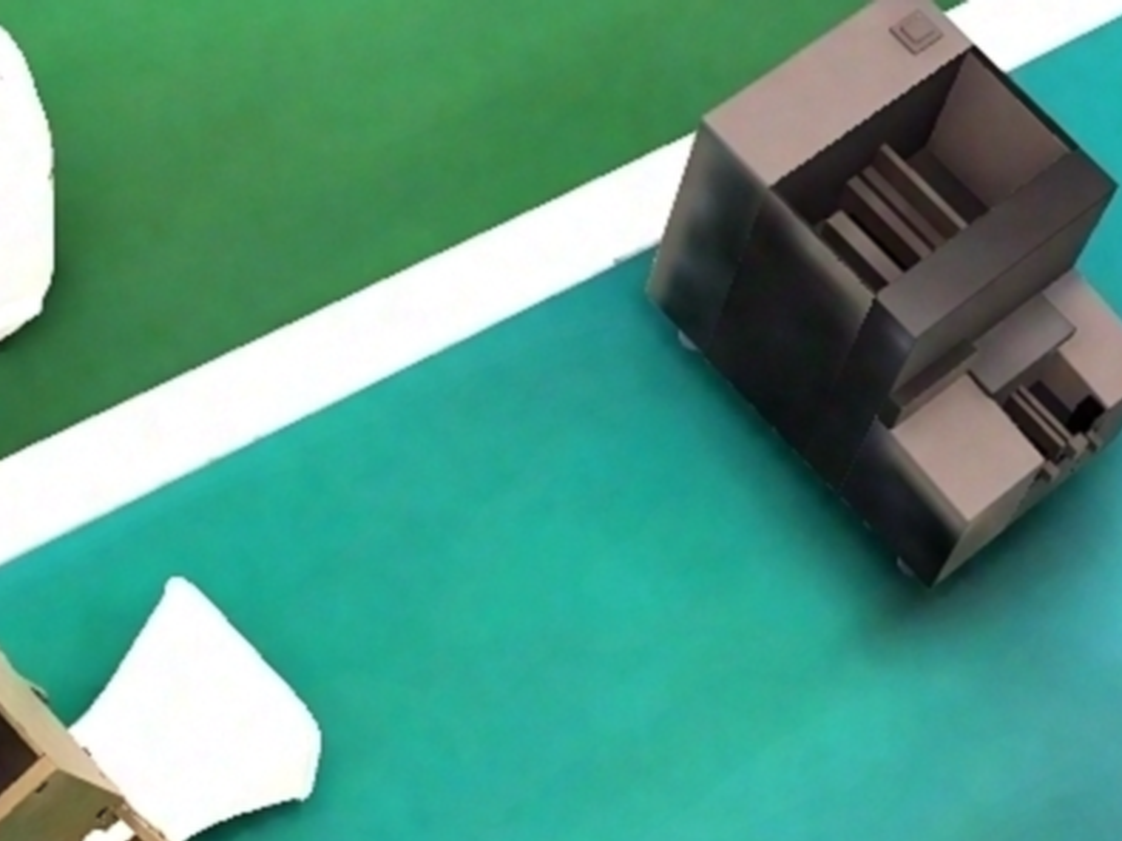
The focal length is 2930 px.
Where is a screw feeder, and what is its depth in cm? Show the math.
Location: (944, 262)
Endpoints: (736, 94), (1088, 459)
Size in the image = sqrt((1088 - 736)^2 + (459 - 94)^2) = 507 px
Actual size: about 21.3 cm
Depth = focal length * actual size / size in the image = 2930 * 21.3 / 507 = 123.1 cm
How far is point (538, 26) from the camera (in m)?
1.380
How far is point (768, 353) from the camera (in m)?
1.238
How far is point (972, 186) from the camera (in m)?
1.267
